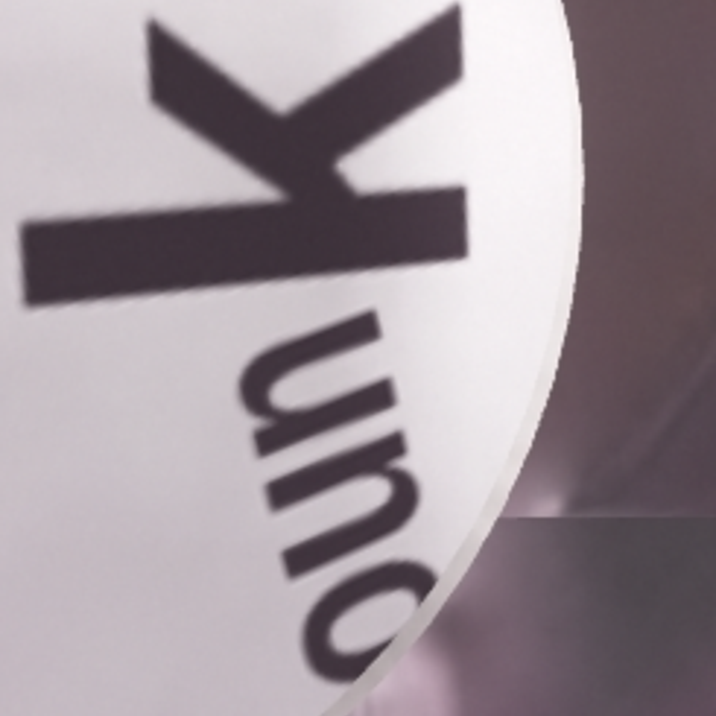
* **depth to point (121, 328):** 6.9 inches
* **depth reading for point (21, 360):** 6.8 inches
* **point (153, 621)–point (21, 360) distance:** 1.2 inches
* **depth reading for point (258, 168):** 7.1 inches
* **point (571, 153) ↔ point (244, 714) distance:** 2.7 inches
